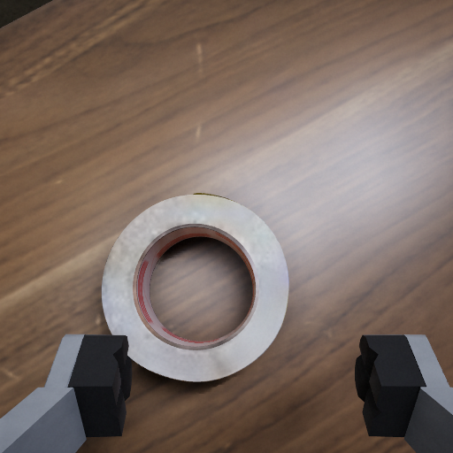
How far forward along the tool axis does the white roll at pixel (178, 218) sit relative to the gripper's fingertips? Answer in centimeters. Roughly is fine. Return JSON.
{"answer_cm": 6}
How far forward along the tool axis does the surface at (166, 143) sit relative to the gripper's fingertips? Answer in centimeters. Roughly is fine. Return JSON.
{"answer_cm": 11}
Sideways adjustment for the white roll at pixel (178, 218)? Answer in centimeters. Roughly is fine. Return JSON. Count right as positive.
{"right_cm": -2}
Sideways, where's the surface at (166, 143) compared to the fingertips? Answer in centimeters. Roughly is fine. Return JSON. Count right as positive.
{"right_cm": -3}
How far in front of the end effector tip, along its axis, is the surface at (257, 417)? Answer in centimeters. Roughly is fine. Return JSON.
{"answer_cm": 4}
